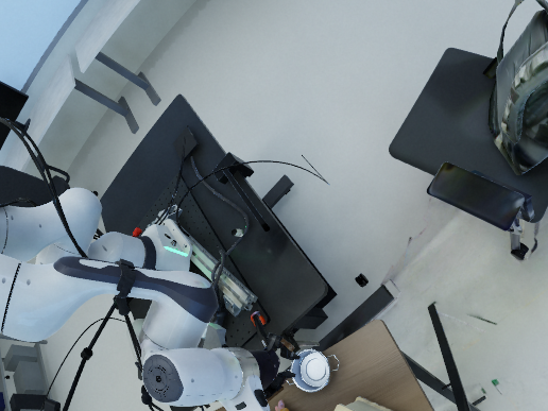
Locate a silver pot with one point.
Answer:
[313, 369]

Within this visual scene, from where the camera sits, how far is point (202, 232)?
1.052m

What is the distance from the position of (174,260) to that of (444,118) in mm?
895

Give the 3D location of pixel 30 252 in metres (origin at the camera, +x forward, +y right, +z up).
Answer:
(0.613, -0.475, -0.088)

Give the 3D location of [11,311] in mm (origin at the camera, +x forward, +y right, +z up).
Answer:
(384, -341, -134)

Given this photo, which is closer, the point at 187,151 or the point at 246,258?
the point at 246,258

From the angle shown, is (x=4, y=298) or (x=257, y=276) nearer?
(x=4, y=298)

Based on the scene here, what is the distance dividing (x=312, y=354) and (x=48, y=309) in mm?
579

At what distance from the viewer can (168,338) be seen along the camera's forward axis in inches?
20.29

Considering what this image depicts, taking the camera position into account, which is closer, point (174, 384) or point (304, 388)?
point (174, 384)

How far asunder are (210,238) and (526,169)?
2.889 feet

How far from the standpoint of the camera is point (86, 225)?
0.724 m

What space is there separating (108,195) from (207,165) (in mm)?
595

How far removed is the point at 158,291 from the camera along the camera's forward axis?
50.7cm

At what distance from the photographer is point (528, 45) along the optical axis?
0.638m

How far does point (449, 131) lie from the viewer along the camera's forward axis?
1.024 metres

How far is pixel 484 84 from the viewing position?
100.0cm

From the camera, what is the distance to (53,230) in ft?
2.154
